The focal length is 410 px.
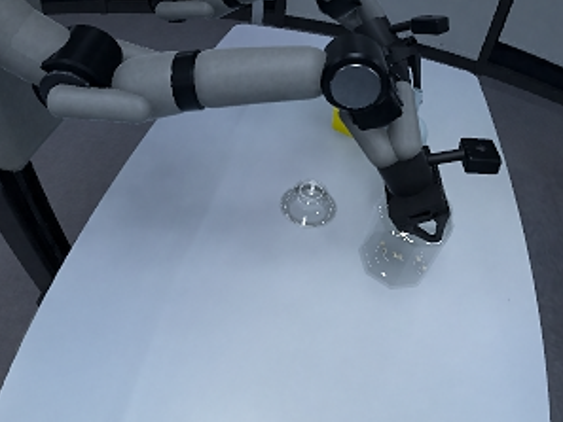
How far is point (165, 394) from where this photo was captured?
1.543ft

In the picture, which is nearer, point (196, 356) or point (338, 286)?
point (196, 356)

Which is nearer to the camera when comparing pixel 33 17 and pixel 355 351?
pixel 33 17

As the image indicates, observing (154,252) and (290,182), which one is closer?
(154,252)

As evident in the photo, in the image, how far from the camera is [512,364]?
20.71 inches

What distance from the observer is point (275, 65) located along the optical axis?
1.175 feet

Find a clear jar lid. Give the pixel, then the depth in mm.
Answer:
(298, 207), 663 mm

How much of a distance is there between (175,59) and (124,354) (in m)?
0.381

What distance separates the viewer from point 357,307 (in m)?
0.581

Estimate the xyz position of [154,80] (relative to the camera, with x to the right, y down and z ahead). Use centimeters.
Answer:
(-12.2, -12.8, 36.8)

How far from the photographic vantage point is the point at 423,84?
1078mm

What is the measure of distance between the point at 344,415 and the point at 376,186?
0.437 metres

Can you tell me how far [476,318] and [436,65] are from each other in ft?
2.956

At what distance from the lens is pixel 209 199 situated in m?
0.704

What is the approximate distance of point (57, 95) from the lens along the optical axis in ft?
1.129

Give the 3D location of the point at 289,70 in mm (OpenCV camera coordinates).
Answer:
(6, -128, 358)

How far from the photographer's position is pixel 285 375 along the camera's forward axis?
1.648 feet

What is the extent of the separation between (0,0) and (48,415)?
0.488 m
